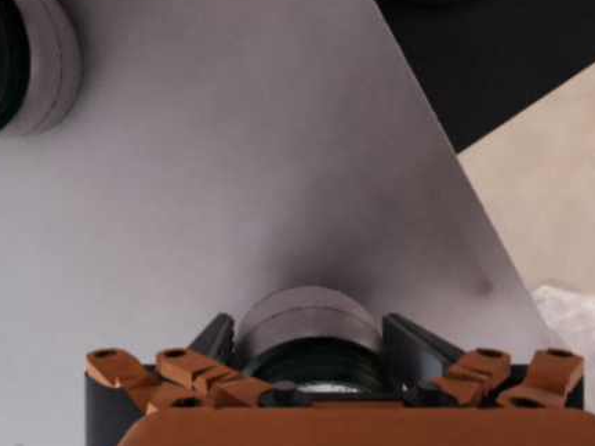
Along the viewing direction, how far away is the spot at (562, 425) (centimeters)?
Roughly 6.2 cm

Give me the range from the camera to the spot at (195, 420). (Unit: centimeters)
Roughly 5.9 cm

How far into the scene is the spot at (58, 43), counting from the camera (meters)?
Roughly 0.140 m

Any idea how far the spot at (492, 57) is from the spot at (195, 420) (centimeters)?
Roughly 49.9 cm

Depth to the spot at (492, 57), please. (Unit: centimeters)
Roughly 44.8 cm

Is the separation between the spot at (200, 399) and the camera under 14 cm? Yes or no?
Yes

